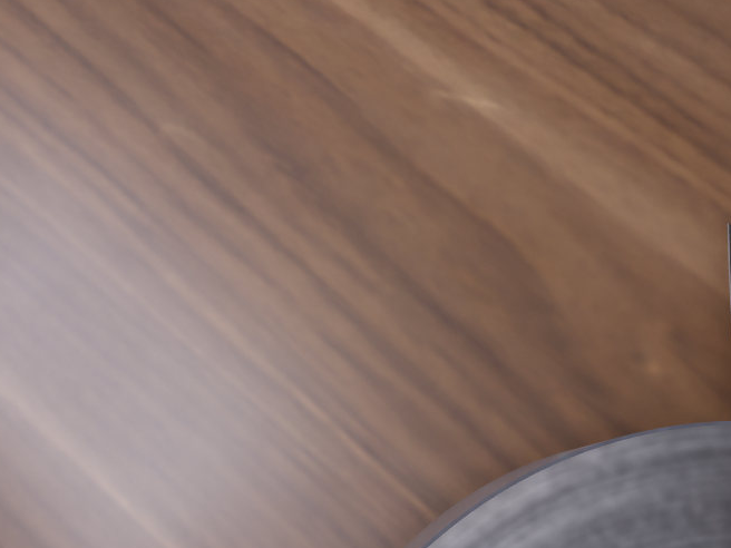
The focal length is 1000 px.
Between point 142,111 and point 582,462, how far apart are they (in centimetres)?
12.5

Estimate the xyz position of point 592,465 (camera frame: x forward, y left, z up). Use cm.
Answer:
(13.0, -2.9, -2.5)

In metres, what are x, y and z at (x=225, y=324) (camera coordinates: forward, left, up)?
(0.199, 0.028, -0.010)

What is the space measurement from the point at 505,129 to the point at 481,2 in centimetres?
3.0

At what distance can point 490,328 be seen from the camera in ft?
0.644

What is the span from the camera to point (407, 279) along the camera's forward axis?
20.0 cm

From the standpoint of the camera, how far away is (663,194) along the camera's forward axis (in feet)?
0.664

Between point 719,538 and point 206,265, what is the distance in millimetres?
113

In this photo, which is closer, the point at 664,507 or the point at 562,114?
the point at 664,507

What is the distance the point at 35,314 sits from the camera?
201 millimetres

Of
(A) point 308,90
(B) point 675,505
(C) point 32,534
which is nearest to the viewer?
(B) point 675,505

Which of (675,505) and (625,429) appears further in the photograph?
(625,429)

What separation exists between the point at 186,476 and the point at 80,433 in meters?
0.023

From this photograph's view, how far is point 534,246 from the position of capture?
0.657ft

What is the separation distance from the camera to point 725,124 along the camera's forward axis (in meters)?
0.206

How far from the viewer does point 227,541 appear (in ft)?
0.614

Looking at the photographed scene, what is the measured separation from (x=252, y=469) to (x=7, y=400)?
51 millimetres

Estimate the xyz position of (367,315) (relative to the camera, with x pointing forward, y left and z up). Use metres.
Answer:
(0.198, 0.000, -0.008)

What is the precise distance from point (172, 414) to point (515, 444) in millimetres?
66

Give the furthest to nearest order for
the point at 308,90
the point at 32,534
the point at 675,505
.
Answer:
1. the point at 308,90
2. the point at 32,534
3. the point at 675,505

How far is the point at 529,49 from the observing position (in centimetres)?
21.2

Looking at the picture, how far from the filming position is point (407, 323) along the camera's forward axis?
0.647ft
